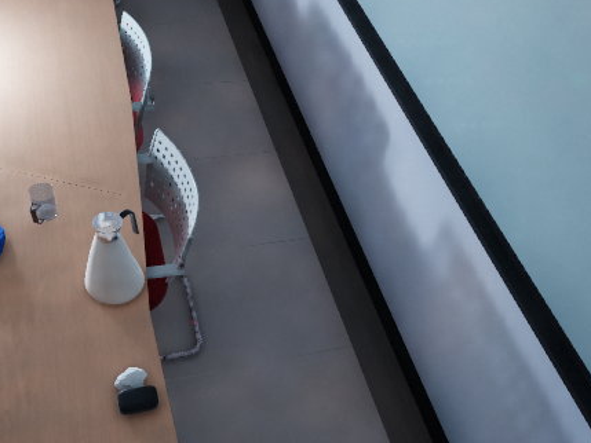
Of the chair at pixel (154, 262) and the white jug at pixel (106, 278), which is a longer way from the camera?
The chair.
So how far away from us is the clear glass cup at pixel (48, 212) in this picture?
Approximately 6.0 feet.
Compute the depth of the small black case at pixel (135, 405) in camera coordinates.
Approximately 4.9 feet.
Find the distance between the surface at (113, 17) and the camera.
Approximately 8.4 feet.
From where this photo was taken, how far away is the surface at (68, 215)?
Approximately 6.1 feet.
For this image, is the surface at (351, 429) less than 20 feet away from the camera?
Yes.
